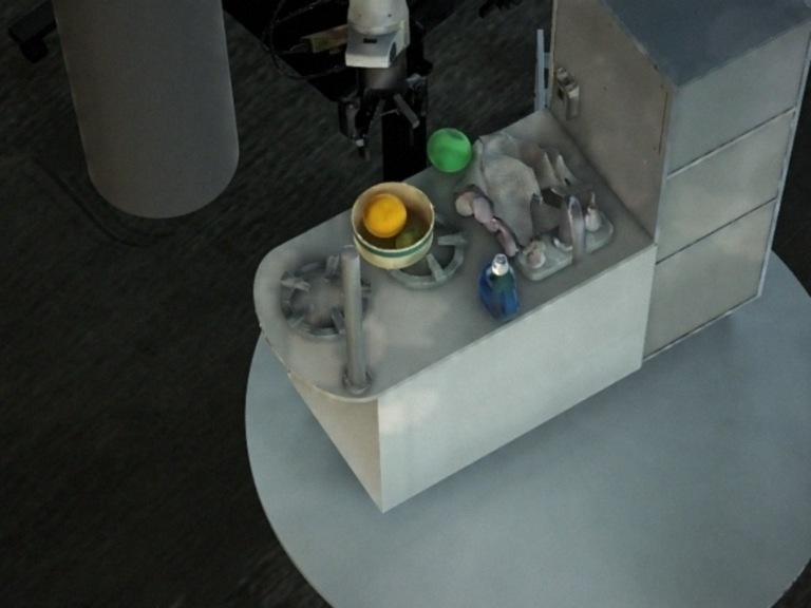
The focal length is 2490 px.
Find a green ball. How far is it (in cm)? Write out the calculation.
Location: (452, 153)
Endpoints: (449, 128), (449, 172)
Apparent size = 172 - 128 = 44 px
Actual size ≈ 6.6 cm
Depth = focal length × actual size / apparent size = 2490 × 6.6 / 44 = 373.5 cm
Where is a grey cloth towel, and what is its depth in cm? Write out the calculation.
Location: (498, 158)
Endpoints: (473, 149), (556, 225)
Apparent size = √((556 - 473)² + (225 - 149)²) = 113 px
Actual size ≈ 17.7 cm
Depth = focal length × actual size / apparent size = 2490 × 17.7 / 113 = 390.0 cm
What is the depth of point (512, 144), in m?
3.831
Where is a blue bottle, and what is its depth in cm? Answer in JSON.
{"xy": [502, 301], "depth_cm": 365.3}
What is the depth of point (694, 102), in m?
3.525
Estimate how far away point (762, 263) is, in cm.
407.8
